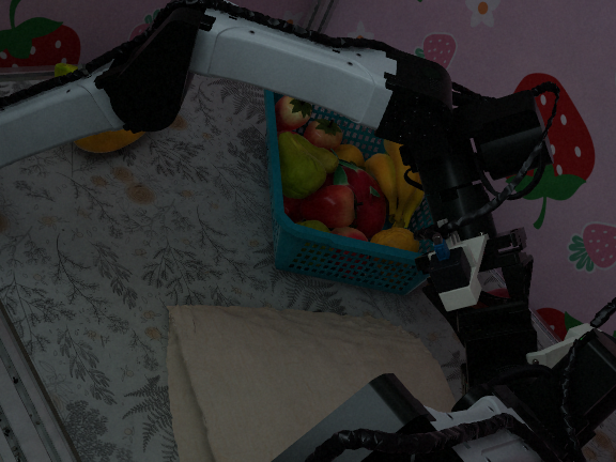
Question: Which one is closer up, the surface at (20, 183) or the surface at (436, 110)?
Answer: surface at (436, 110)

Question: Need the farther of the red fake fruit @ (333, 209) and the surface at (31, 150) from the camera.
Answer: red fake fruit @ (333, 209)

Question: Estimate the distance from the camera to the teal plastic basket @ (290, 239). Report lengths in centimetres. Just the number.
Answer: 110.9

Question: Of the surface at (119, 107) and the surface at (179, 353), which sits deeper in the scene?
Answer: surface at (179, 353)

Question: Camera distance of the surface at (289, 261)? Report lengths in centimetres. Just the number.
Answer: 114.9

